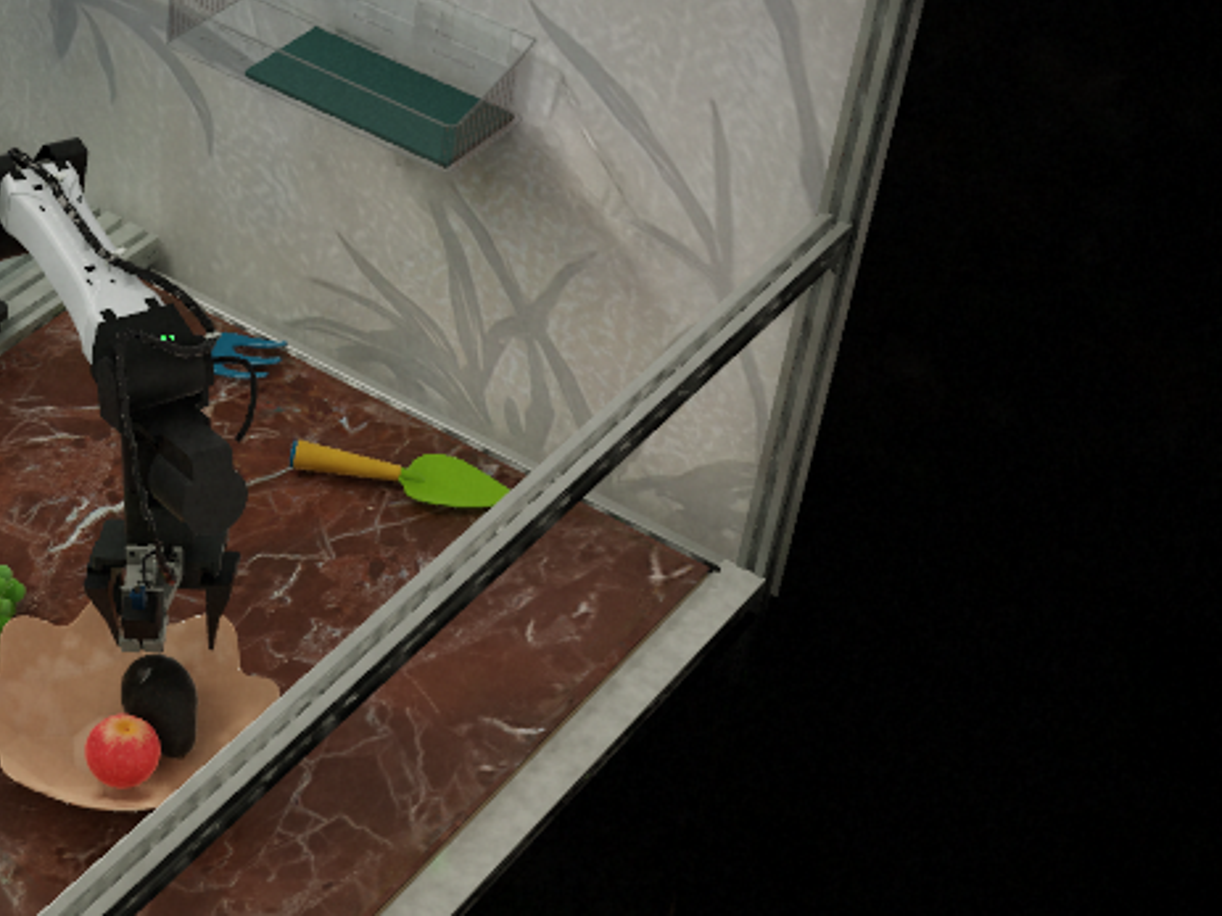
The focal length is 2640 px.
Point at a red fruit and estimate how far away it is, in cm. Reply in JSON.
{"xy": [112, 764], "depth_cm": 211.1}
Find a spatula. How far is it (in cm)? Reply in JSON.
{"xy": [450, 473], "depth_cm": 250.1}
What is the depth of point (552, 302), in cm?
249.0
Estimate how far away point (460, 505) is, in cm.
245.9
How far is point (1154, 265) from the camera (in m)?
3.338
